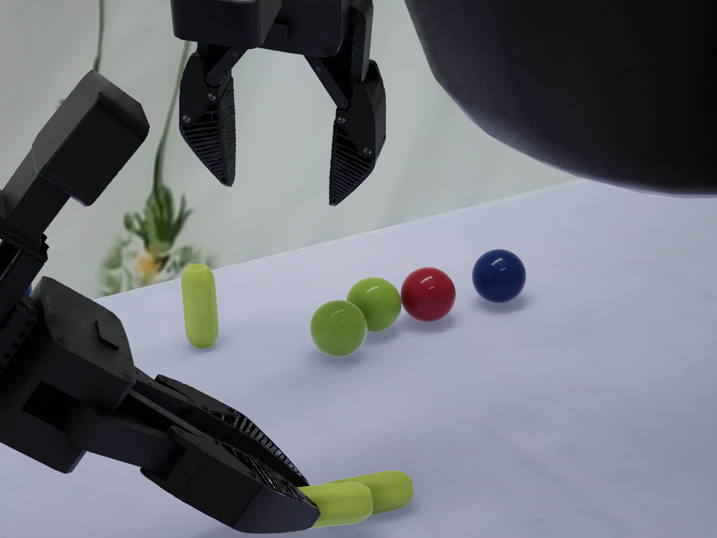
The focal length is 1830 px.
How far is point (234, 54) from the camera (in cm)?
104.0
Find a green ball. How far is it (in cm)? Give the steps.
Location: (330, 332)
Endpoints: (338, 299), (338, 357)
Size in pixels = 357 - 299 = 58 px
Physical size ~ 3.4 cm
Depth = focal length * physical size / size in pixels = 1830 * 3.4 / 58 = 107.3 cm
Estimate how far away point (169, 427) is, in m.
0.851
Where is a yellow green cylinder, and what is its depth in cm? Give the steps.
Location: (202, 331)
Endpoints: (196, 263), (203, 348)
Size in pixels = sqrt((203 - 196)**2 + (348 - 263)**2) = 85 px
Physical size ~ 5.3 cm
Depth = focal length * physical size / size in pixels = 1830 * 5.3 / 85 = 114.1 cm
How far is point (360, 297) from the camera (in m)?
1.126
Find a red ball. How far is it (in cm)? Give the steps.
Location: (426, 299)
Endpoints: (400, 294), (455, 294)
Size in pixels = 455 - 400 = 55 px
Physical size ~ 3.5 cm
Depth = focal length * physical size / size in pixels = 1830 * 3.5 / 55 = 116.5 cm
